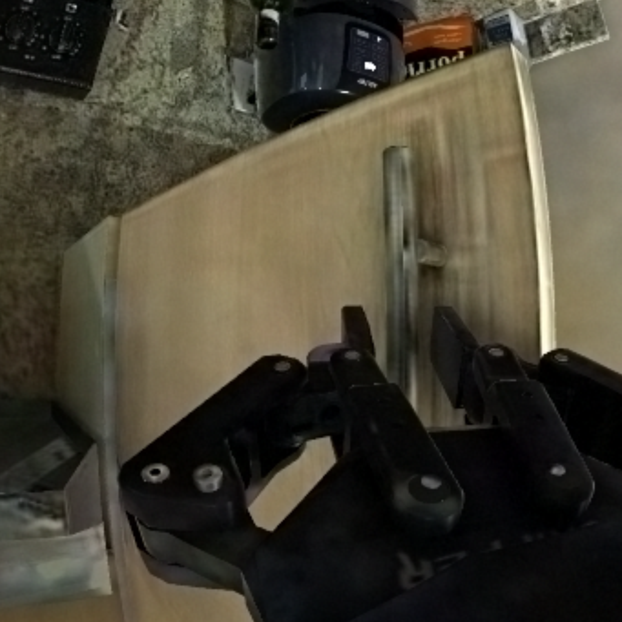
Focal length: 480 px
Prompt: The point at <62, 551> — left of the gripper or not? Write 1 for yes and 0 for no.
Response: 1

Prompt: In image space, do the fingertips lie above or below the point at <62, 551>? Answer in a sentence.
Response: The fingertips appear above the point at <62, 551> in the 2D image.

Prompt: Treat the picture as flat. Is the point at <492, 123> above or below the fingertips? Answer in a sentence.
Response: In the picture, the point at <492, 123> is above the fingertips.

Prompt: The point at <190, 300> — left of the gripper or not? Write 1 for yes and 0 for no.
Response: 1

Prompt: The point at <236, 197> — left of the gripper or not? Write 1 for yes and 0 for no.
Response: 1

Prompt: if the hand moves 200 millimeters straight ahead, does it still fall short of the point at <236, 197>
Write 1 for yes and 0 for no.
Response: 0

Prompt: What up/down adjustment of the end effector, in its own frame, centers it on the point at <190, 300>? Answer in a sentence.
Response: Move the gripper 50 millimeters down.

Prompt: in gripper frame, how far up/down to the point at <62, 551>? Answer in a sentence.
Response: You'd move 296 millimeters down.

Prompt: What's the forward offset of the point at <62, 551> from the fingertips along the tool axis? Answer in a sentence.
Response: It's 115 millimeters.

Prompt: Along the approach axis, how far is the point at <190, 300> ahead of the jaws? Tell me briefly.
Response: Something like 160 millimeters.

